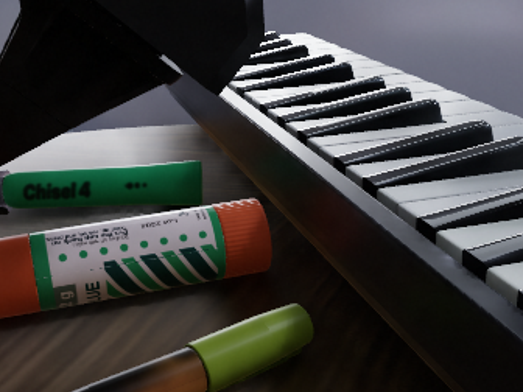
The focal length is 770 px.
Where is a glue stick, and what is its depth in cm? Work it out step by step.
Location: (64, 257)
Opposite edges: (34, 272), (269, 233)
Size in the image = sqrt((269 - 34)**2 + (272 - 233)**2) = 238 px
Physical size ~ 7.7 cm
Distance = focal length * physical size / size in the image = 770 * 7.7 / 238 = 24.9 cm
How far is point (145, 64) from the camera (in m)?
0.219
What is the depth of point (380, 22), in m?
1.987
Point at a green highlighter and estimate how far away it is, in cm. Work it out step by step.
Location: (56, 185)
Opposite edges: (1, 186), (202, 182)
Size in the image = sqrt((202 - 1)**2 + (186 - 182)**2) = 201 px
Physical size ~ 8.6 cm
Distance = focal length * physical size / size in the image = 770 * 8.6 / 201 = 32.9 cm
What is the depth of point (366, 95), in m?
0.302
